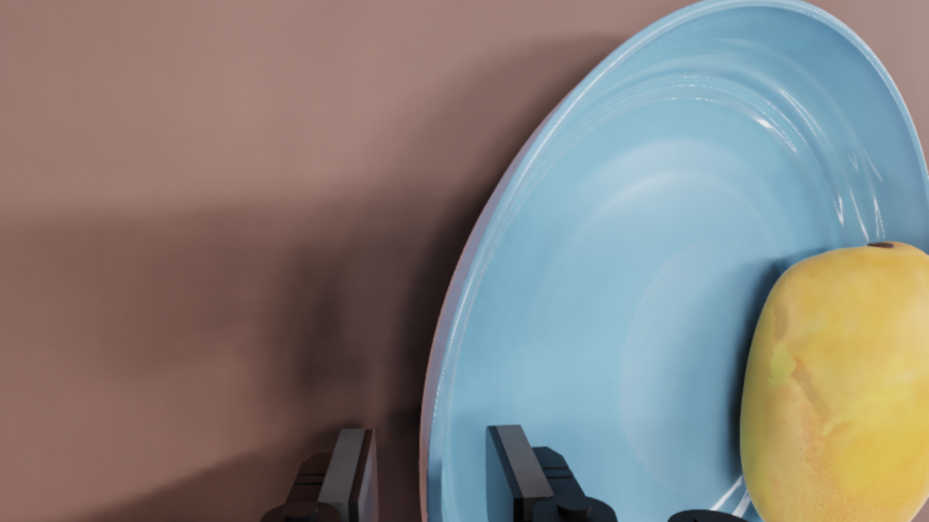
Prompt: Distance between end-effector fingertips and the spot at pixel (x=830, y=169)? No need to be exact.
Response: 17 cm.

Prompt: How far left or right of the fingertips is the spot at pixel (x=629, y=421)? No need to be exact.
Response: 6 cm right.

Prompt: gripper pushed 10 cm where it points... still short of the spot at pixel (x=629, y=421)? Return a boolean.
Response: False

